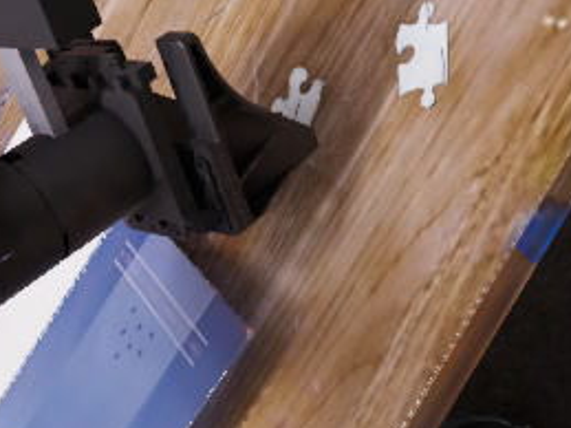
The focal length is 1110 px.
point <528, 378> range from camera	147.6 cm
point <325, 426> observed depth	55.2 cm
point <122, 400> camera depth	60.6 cm
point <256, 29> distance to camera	67.7 cm
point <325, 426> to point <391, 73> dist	18.6 cm
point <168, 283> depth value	61.3 cm
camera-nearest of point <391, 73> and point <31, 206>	Point <31, 206>
